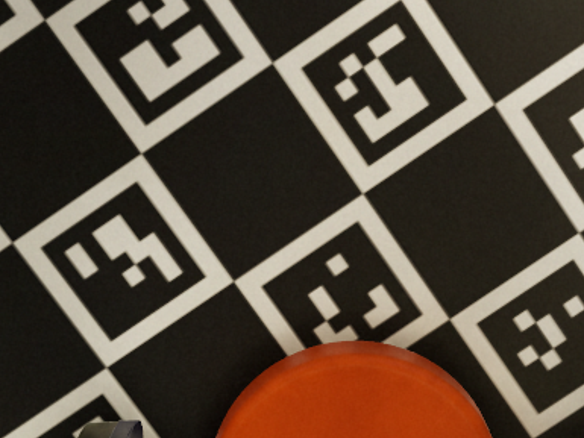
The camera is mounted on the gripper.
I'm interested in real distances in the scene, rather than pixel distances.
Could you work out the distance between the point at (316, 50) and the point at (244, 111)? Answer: about 12 mm
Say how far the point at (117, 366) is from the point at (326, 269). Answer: about 30 mm
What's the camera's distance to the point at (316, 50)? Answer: about 170 mm
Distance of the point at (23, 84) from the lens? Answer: about 170 mm
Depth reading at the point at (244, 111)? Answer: about 171 mm
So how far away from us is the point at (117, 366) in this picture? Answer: about 177 mm
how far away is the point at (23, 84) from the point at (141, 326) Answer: about 34 mm
